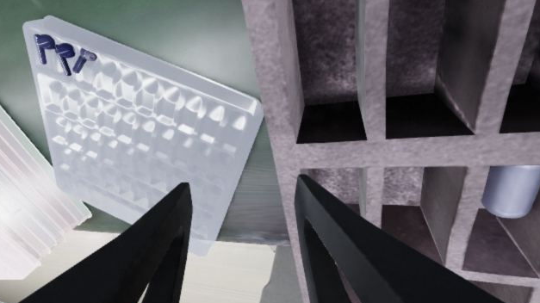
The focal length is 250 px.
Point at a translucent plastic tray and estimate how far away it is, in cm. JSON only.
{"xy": [190, 136], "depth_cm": 25.5}
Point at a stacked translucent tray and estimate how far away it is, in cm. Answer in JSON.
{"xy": [44, 176], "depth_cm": 38.5}
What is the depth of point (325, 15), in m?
0.176
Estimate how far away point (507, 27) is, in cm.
10.4
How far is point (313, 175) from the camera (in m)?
0.246
